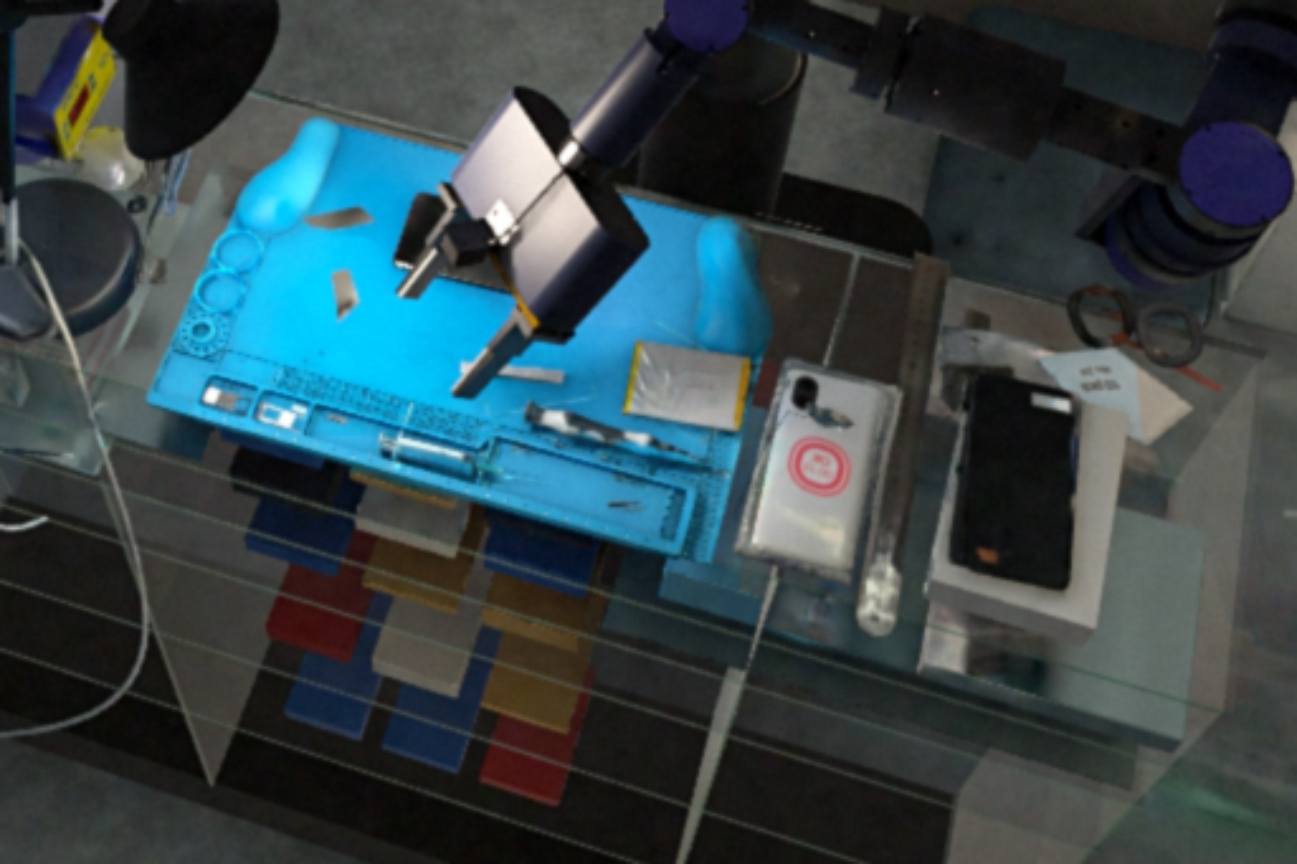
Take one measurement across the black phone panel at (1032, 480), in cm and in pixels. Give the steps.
Real size ≈ 7.7 cm
Edges: (967, 476), (1076, 484)
Apparent size = √((1076 − 967)² + (484 − 476)²) = 109 px
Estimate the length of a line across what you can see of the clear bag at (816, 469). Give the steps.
Real size ≈ 8.6 cm
Edges: (757, 455), (873, 484)
Apparent size = √((873 − 757)² + (484 − 455)²) = 120 px
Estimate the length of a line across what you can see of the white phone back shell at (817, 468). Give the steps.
Real size ≈ 7.1 cm
Edges: (770, 459), (866, 479)
Apparent size = √((866 − 770)² + (479 − 459)²) = 98 px
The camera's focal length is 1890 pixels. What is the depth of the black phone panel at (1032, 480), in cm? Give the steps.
Distance = focal length × real size / apparent size = 1890 × 7.7 / 109 = 133.5 cm
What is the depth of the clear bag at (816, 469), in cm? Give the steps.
Distance = focal length × real size / apparent size = 1890 × 8.6 / 120 = 135.4 cm
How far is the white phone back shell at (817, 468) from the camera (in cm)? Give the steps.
Distance = focal length × real size / apparent size = 1890 × 7.1 / 98 = 136.9 cm
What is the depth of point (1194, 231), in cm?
120.8
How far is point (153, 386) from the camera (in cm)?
146.3
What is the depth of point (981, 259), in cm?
287.3
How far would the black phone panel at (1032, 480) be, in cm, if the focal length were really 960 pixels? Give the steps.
Distance = focal length × real size / apparent size = 960 × 7.7 / 109 = 67.8 cm
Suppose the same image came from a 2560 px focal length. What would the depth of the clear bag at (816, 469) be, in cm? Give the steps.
Distance = focal length × real size / apparent size = 2560 × 8.6 / 120 = 183.5 cm
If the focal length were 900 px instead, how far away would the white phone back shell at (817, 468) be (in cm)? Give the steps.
Distance = focal length × real size / apparent size = 900 × 7.1 / 98 = 65.2 cm
